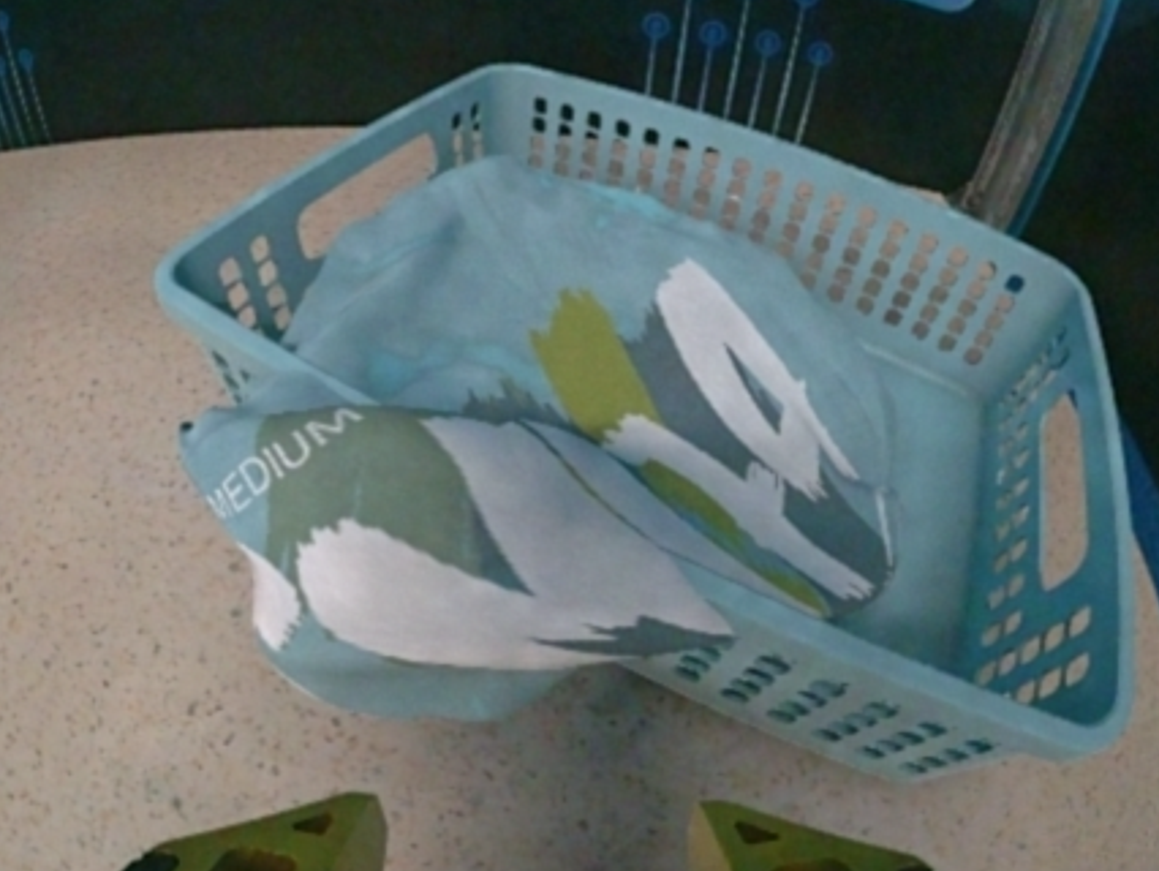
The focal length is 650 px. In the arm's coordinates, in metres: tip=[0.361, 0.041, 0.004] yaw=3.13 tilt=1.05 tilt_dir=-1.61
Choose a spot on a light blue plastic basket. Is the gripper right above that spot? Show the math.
Light blue plastic basket: pixel (882, 689)
Spot straight below the gripper: (525, 836)
Offset right in the picture ~ 0.069 m
Offset up in the picture ~ 0.020 m
Picture right, in the arm's axes = (cos(yaw), sin(yaw)) = (cos(3.13), sin(3.13)) = (-1.000, 0.012)
Picture up, in the arm's axes = (-sin(yaw), cos(yaw)) = (-0.012, -1.000)
Move = offset right * picture right + offset up * picture up = 0.069 * (-1.000, 0.012) + 0.020 * (-0.012, -1.000) = (-0.069, -0.019) m
Goal = tip + move = (0.361, 0.041) + (-0.069, -0.019) = (0.292, 0.022) m
Distance to move = sqrt((-0.069)**2 + (-0.019)**2) = 0.072 m
Lined up (within 0.02 m)? 0.072 >= 0.02, so no
